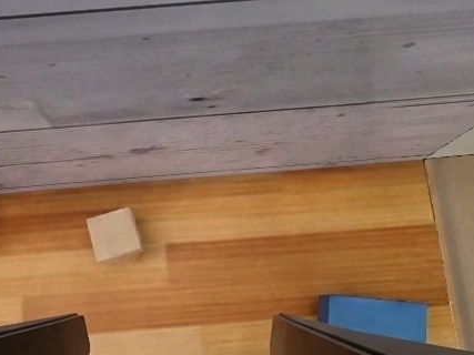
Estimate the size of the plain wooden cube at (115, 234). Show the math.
Actual size ≈ 3.0 cm
Edge pixels: (91, 241), (137, 228)
Size in pixels = √((137 - 91)² + (241 - 228)²) = 48 px
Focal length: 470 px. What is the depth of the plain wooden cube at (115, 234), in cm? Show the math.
Depth = focal length · actual size / size in pixels = 470 · 3.0 / 48 = 29.4 cm
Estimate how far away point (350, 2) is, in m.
0.149
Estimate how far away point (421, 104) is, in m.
0.240
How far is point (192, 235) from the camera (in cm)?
34.0
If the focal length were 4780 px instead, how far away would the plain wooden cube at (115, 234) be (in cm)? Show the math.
Depth = focal length · actual size / size in pixels = 4780 · 3.0 / 48 = 298.8 cm
